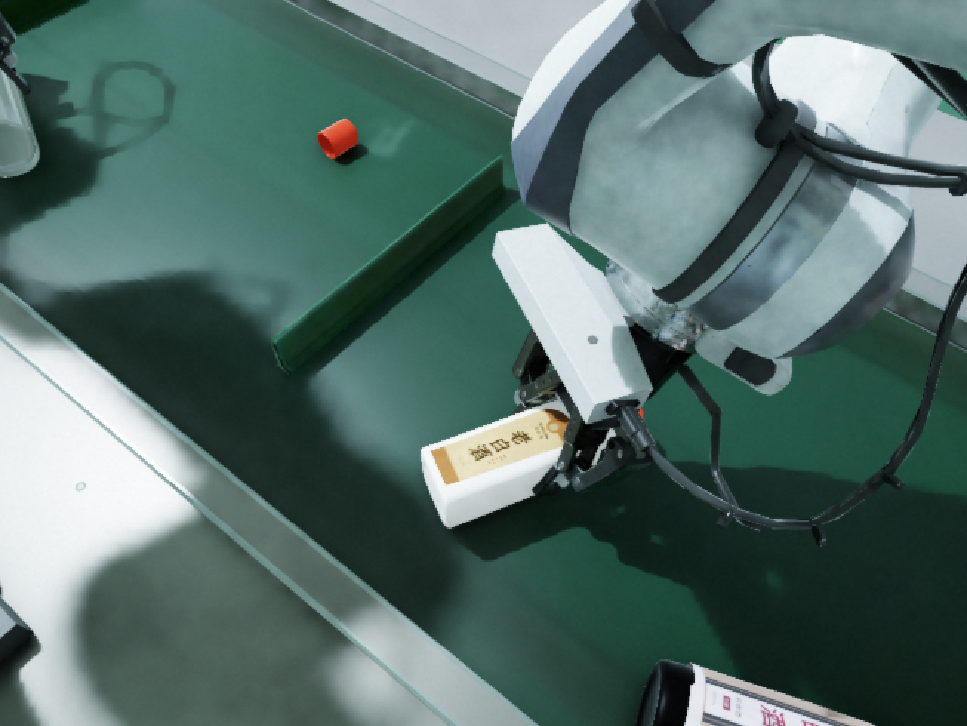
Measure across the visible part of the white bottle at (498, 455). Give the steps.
Real span ≈ 6.5 cm
Edge pixels: (487, 425), (515, 501)
Span in pixels = √((515 - 487)² + (501 - 425)²) = 81 px
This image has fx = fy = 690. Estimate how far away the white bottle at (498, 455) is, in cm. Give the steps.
Depth = focal length × real span / span in pixels = 690 × 6.5 / 81 = 55.4 cm
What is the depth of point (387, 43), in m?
0.87
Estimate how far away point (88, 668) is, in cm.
48.5
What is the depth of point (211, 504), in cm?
53.0
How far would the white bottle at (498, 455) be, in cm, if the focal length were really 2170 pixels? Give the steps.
Depth = focal length × real span / span in pixels = 2170 × 6.5 / 81 = 174.1 cm
